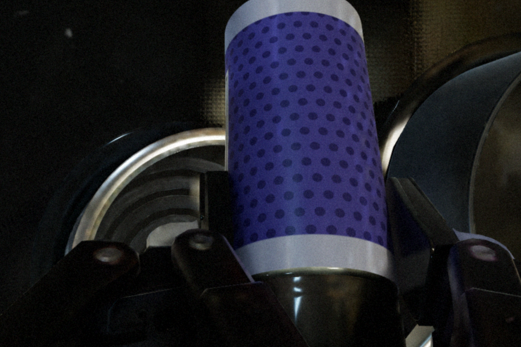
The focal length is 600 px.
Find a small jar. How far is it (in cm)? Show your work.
Pixel: (311, 139)
Endpoints: (225, 157), (377, 137)
Span in the image = √((377 - 225)² + (157 - 137)²) = 153 px
Real span ≈ 4.2 cm
Depth = focal length × real span / span in the image = 600 × 4.2 / 153 = 16.5 cm
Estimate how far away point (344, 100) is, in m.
0.161
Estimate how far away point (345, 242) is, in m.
0.139
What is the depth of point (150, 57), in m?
0.382
